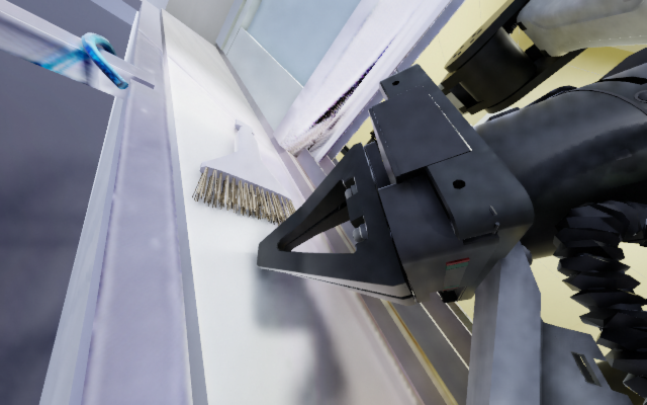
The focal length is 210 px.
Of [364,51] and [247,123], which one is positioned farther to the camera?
[247,123]

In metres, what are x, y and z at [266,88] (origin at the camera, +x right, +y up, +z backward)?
(-0.089, 0.178, -0.329)

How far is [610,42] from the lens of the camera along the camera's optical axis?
0.15 meters

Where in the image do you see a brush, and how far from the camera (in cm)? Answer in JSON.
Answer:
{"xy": [245, 168], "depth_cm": 16.5}

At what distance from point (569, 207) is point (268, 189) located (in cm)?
15.8

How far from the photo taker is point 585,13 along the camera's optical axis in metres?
0.15

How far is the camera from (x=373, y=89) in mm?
244

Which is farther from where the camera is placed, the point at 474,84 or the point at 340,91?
the point at 474,84

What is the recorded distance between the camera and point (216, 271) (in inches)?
3.98

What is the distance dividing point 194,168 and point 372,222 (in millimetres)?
130

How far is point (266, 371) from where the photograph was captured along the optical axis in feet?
0.28

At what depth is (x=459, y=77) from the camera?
27.4cm

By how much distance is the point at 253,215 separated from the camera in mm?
150

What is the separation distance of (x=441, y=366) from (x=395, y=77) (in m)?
0.17

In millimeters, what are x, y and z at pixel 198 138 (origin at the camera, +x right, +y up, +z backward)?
(-105, 54, -177)

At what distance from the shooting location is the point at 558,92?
12.0 cm

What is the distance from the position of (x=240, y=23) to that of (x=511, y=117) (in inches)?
22.99

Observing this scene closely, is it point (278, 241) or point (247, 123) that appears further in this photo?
point (247, 123)
